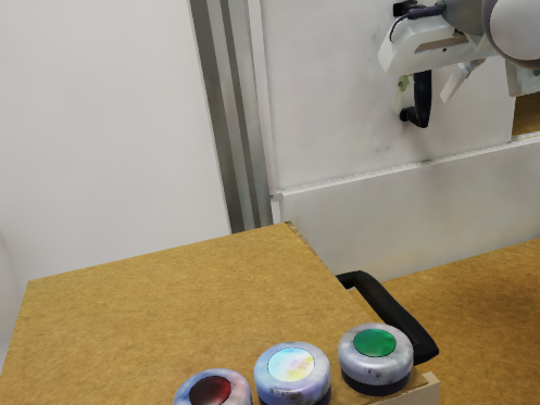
Which one is closer to the lens, the green-topped button at (376, 370) or the spot at pixel (407, 237), in this image?
the green-topped button at (376, 370)
Tell me how far it is between the green-topped button at (376, 370) and the spot at pixel (416, 387).
approximately 5.3 cm
From this vantage point, how far off is the spot at pixel (416, 387)?
approximately 43.7 cm
The spot at pixel (41, 302) and the spot at pixel (184, 365): which one is nearer to the camera?
the spot at pixel (184, 365)
How far away from the viewer does the spot at pixel (175, 276) sit?
approximately 69.2 cm
Out of the spot at pixel (98, 333) and the spot at pixel (234, 128), which is closer in?
the spot at pixel (98, 333)
